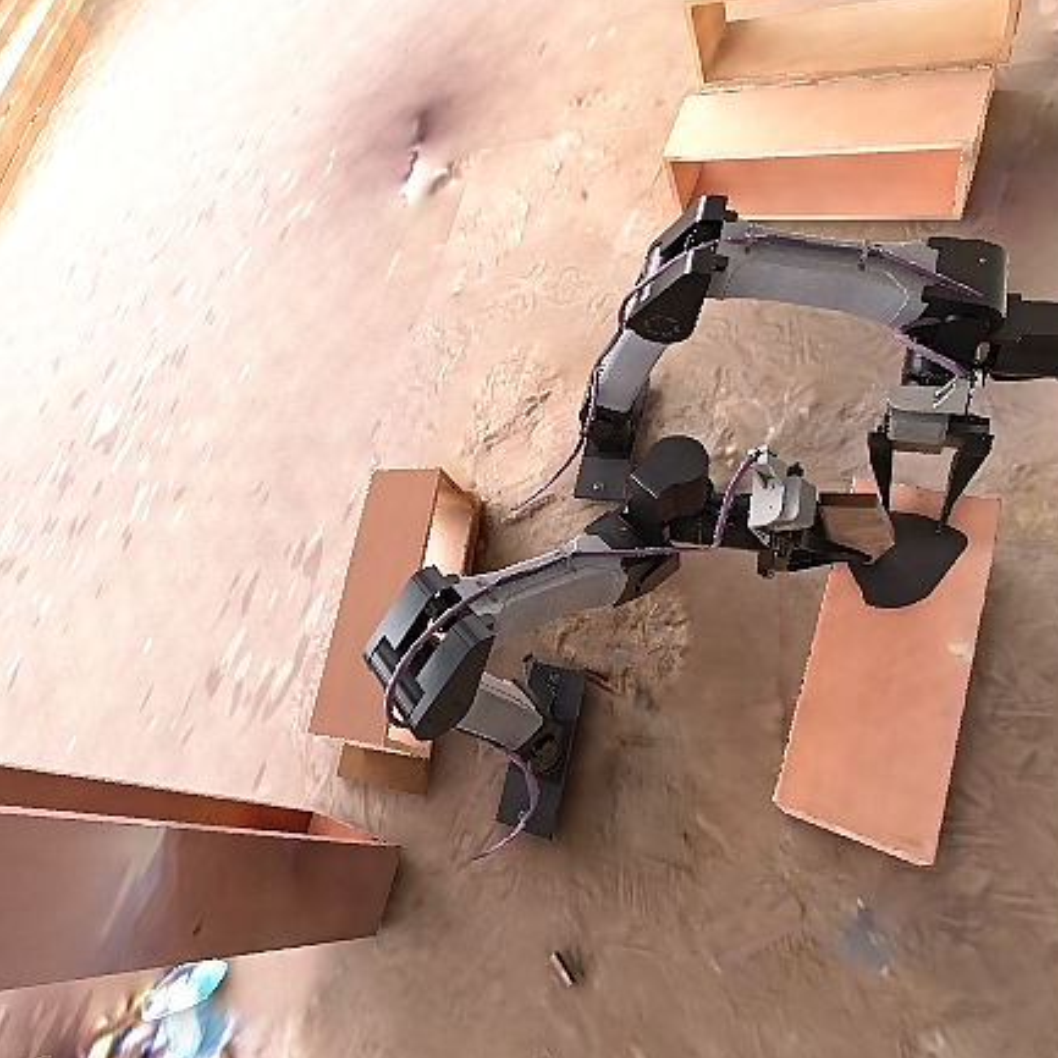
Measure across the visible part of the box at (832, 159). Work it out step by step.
Real size ~ 18.9 cm
Edges: (825, 83), (838, 219)
Size in pixels = sqrt((838 - 825)**2 + (219 - 83)**2) = 137 px
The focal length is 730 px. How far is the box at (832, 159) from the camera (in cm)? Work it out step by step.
Depth = focal length * real size / size in pixels = 730 * 18.9 / 137 = 100.7 cm
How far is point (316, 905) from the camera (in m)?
0.81
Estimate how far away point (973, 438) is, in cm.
64.3
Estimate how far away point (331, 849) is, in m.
0.82
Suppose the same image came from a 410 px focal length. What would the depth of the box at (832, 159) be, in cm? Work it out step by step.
Depth = focal length * real size / size in pixels = 410 * 18.9 / 137 = 56.6 cm
